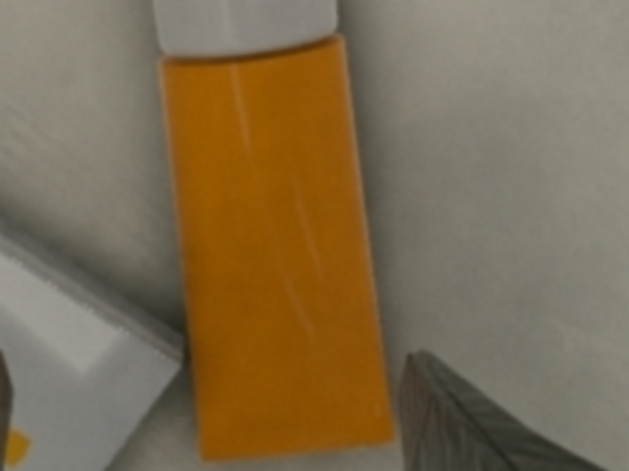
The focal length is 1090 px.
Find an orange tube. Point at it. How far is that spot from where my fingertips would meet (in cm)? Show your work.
Where the fingertips would meet: pixel (197, 334), depth ≈ 14.3 cm
Orange tube: pixel (276, 167), depth ≈ 20.3 cm
Forward = object depth - fingertip depth = 20.3 - 14.3 = 6.0 cm
Right of the fingertips ≈ 1.3 cm
Down from the fingertips ≈ -3.2 cm
Total distance = √(forward² + right² + down²) = √(6.0² + 1.3² + (-3.2)²) = 6.9 cm
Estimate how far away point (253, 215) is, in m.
0.21
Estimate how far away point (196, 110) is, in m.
0.20
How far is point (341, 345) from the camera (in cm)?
22.7
